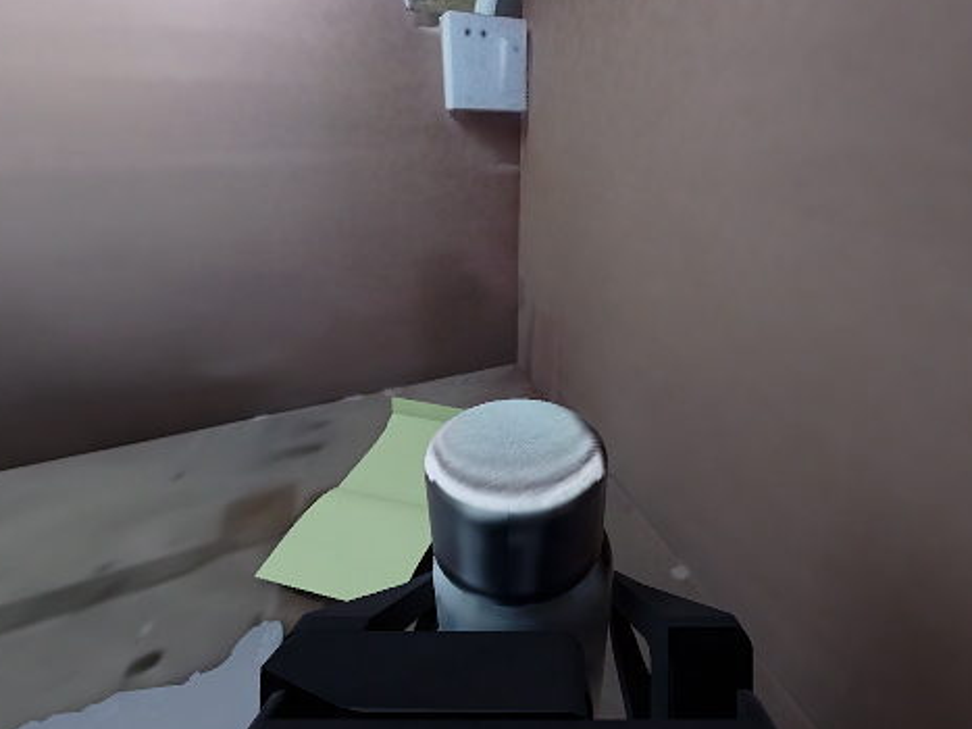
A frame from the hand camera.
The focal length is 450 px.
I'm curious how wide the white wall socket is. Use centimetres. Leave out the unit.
8.9
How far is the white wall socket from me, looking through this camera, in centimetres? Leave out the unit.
47.7
